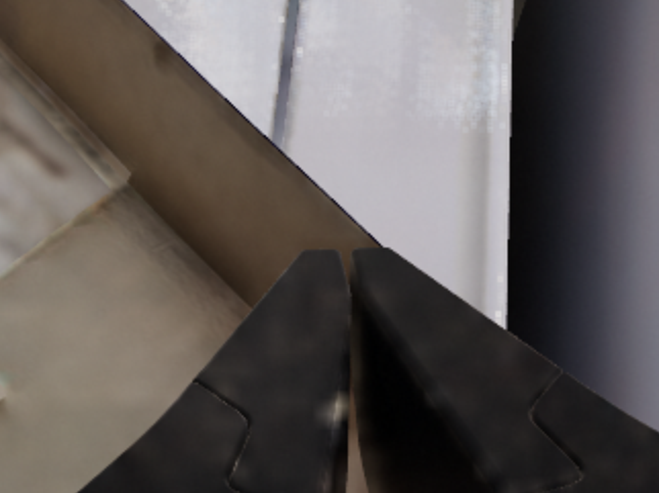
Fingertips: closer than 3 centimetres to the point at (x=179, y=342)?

nope

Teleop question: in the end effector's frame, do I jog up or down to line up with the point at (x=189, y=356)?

down

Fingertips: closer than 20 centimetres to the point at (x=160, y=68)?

yep

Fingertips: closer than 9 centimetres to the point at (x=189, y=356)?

yep

